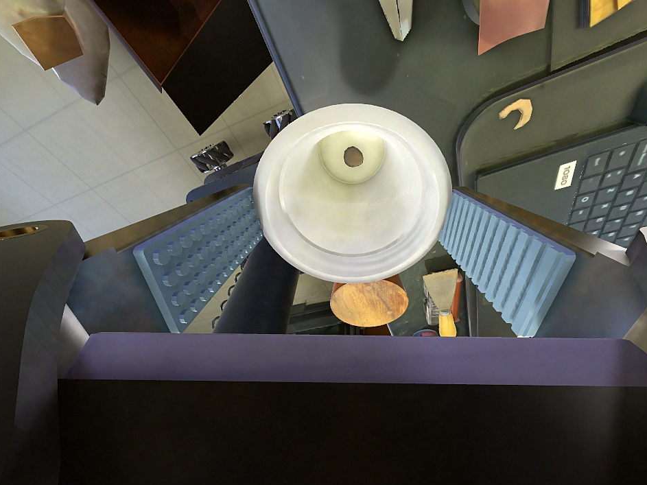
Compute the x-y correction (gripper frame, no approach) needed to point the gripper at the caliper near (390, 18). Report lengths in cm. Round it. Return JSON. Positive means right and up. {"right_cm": 3, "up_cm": 11}
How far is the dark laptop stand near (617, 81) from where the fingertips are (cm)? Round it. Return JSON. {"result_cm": 26}
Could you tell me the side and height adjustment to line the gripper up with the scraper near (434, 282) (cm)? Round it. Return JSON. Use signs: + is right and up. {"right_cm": 12, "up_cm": -16}
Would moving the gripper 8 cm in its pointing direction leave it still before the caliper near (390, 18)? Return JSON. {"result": true}
